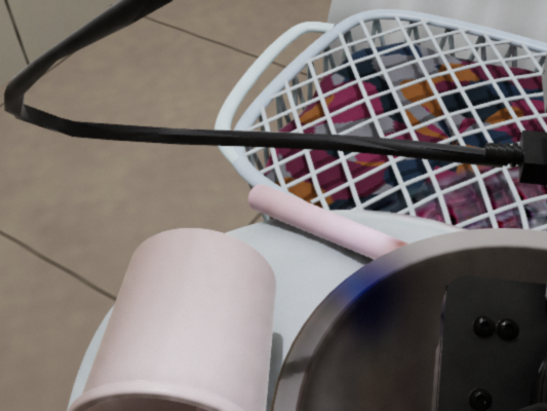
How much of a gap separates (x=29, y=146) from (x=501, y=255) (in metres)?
1.101

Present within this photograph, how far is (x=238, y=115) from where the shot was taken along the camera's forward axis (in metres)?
1.293

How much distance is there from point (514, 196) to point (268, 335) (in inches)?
13.42

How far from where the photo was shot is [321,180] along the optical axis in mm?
727

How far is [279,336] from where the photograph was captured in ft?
1.588

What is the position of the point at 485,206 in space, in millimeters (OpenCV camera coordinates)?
(190, 0, 661)

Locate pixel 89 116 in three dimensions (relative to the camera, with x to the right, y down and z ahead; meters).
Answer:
(-0.326, -0.157, 1.319)

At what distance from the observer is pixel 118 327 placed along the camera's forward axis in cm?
39.3

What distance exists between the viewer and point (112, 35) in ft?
4.888

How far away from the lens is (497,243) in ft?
1.005

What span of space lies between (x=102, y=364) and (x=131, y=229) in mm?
760

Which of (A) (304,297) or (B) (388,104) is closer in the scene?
(A) (304,297)

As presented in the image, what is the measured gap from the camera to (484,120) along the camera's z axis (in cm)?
76.8

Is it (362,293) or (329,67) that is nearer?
(362,293)

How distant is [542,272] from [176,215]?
0.870 metres

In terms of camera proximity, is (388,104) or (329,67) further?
(329,67)

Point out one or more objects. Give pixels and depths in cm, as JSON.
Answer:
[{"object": "pink handled brush", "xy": [297, 215], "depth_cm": 54.2}, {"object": "white lattice", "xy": [525, 42], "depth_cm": 82.0}]

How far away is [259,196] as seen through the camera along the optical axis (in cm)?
56.3
